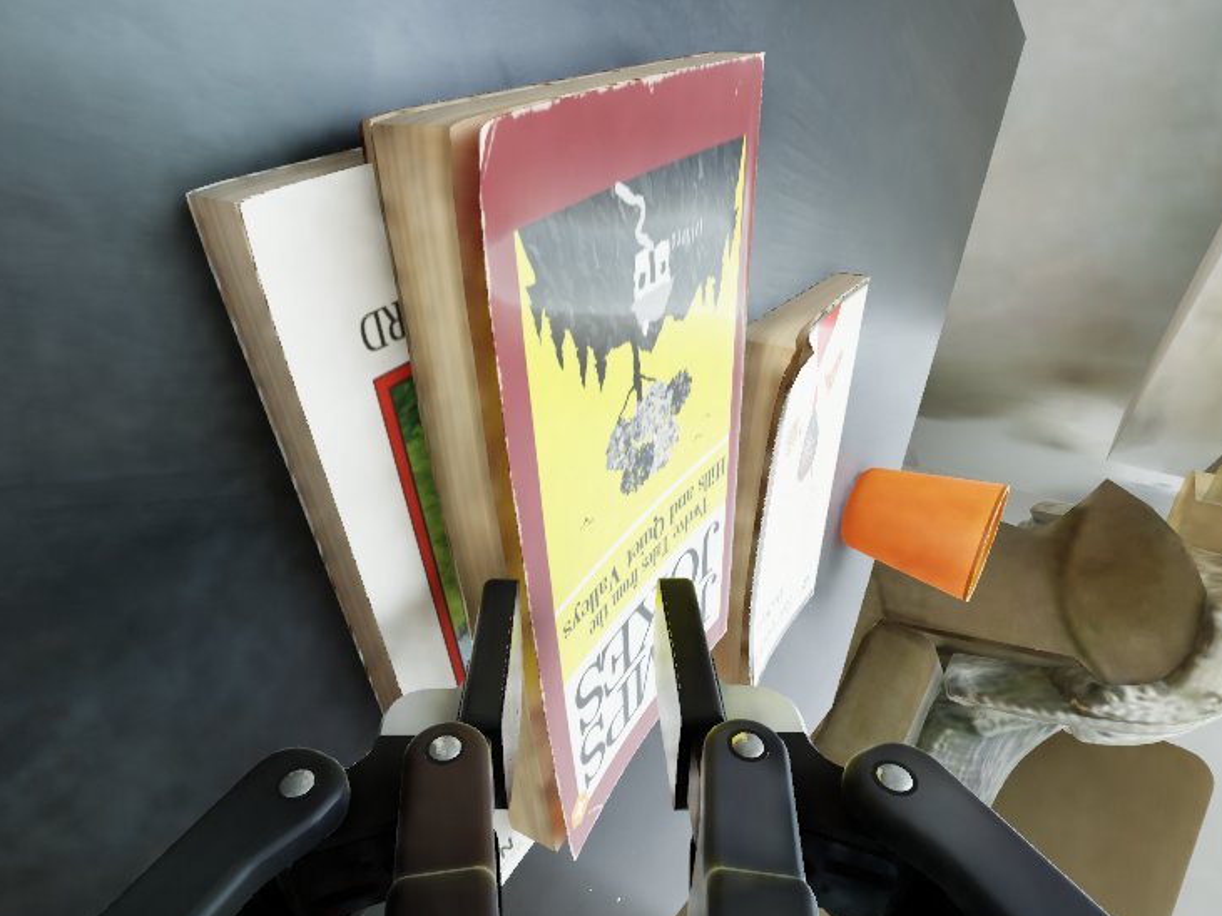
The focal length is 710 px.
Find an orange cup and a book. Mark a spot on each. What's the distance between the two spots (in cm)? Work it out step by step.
Orange cup: pixel (940, 530), depth: about 42.8 cm
Book: pixel (283, 243), depth: about 9.9 cm
Offset in the image plane: about 26.4 cm
Depth offset = 42.8 - 9.9 = 32.9 cm
Distance = sqrt(offset in the image plane^2 + depth offset^2) = sqrt(26.4^2 + 32.9^2) = 42.2 cm
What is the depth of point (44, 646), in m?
0.102
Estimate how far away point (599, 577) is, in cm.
16.7
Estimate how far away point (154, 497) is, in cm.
10.9
